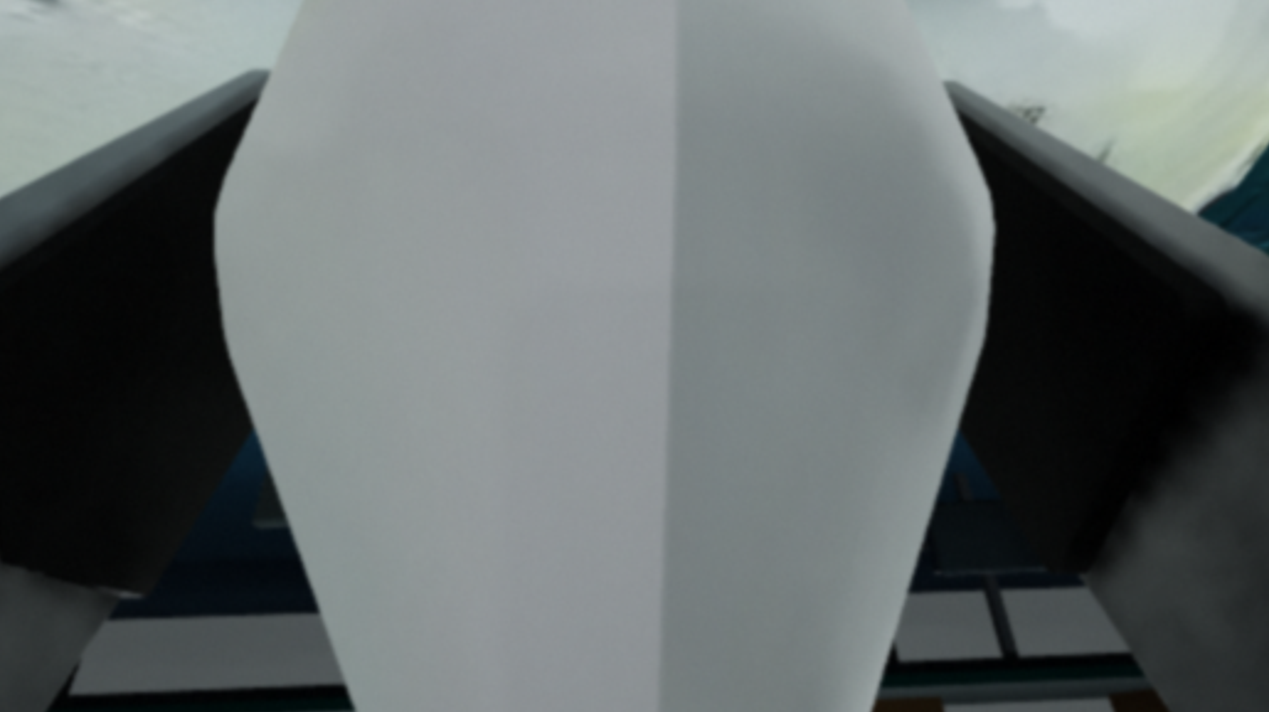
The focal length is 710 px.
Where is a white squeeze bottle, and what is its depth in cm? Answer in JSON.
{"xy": [609, 107], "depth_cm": 4.2}
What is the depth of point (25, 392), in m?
0.045
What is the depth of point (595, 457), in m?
0.040
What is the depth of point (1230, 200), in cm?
26.0
